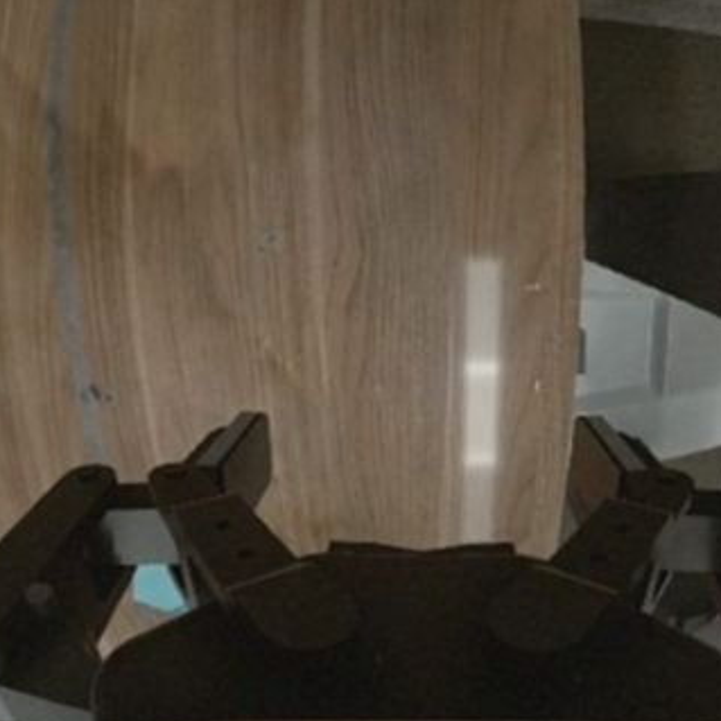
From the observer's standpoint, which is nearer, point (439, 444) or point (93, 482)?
point (93, 482)

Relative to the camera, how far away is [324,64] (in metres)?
0.376

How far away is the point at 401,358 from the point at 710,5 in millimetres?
1127

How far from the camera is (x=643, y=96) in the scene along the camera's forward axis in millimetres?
1058

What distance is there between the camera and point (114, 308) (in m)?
0.464

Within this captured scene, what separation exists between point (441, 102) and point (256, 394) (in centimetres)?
29.3

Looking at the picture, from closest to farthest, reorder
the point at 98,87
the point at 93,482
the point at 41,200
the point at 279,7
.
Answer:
1. the point at 93,482
2. the point at 279,7
3. the point at 98,87
4. the point at 41,200

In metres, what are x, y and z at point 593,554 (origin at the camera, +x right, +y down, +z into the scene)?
(0.033, 0.029, 0.069)

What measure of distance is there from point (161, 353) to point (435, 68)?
13.57 inches

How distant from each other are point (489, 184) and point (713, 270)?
247mm

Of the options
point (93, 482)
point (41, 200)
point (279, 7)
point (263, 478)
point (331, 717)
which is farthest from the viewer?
point (41, 200)

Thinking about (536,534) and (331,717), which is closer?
(331,717)

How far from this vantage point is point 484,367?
1.428ft

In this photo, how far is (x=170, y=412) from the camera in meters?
0.487

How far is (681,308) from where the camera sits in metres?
0.871

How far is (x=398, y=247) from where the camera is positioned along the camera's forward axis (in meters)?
0.414

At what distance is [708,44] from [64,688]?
156.6 cm

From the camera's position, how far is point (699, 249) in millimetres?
448

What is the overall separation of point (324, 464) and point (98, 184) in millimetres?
331

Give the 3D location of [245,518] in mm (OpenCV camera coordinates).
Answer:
(-19, 26, 82)

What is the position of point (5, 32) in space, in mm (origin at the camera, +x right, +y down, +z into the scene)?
(-388, -321, 395)

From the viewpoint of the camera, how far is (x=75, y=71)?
400mm

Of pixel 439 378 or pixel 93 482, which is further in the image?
pixel 439 378
